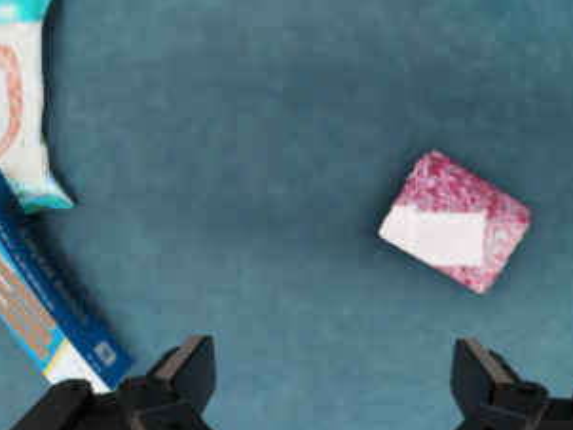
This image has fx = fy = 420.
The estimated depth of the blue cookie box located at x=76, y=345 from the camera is eleven inches.
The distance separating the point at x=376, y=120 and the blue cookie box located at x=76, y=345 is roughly eleven inches.
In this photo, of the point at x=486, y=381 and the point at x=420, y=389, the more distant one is the point at x=420, y=389.
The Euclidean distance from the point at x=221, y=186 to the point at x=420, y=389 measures nine inches.
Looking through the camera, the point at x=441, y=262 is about eleven inches away.
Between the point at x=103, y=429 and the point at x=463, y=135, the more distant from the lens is the point at x=463, y=135.
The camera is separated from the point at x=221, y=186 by twelve inches.
